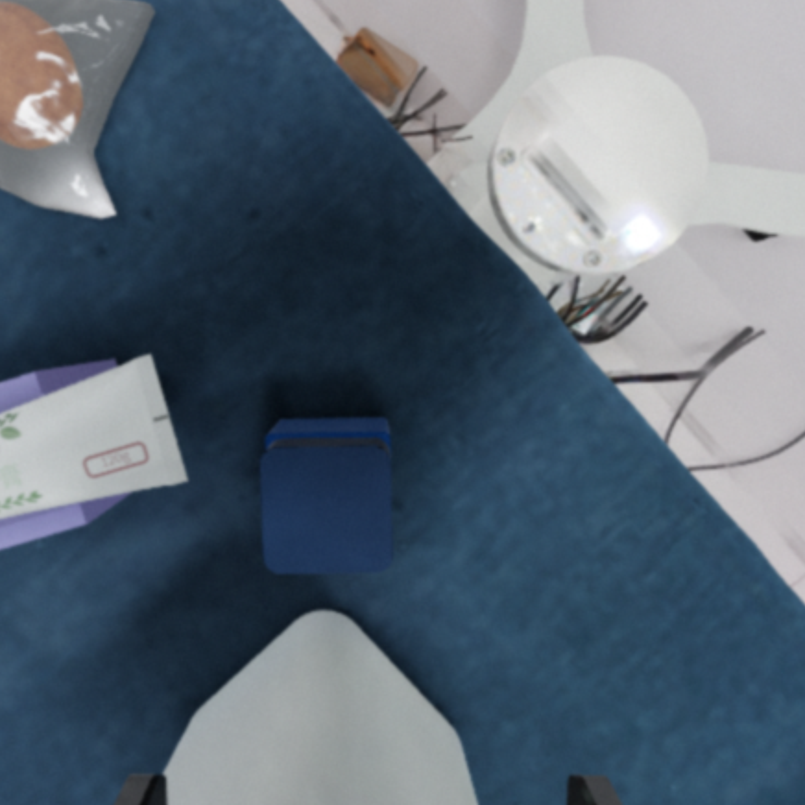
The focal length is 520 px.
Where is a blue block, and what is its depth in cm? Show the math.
Pixel: (324, 504)
Endpoints: (324, 419), (328, 573)
Apparent size = √((328 − 324)² + (573 − 419)²) = 154 px
Real size ≈ 7.7 cm
Depth = focal length × real size ÷ apparent size = 520 × 7.7 ÷ 154 = 26.0 cm
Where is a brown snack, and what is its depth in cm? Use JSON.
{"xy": [26, 50], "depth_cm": 25.5}
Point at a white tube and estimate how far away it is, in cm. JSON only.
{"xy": [106, 434], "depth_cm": 22.0}
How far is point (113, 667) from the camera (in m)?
0.307
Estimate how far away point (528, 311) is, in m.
0.287
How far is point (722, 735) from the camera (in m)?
0.300
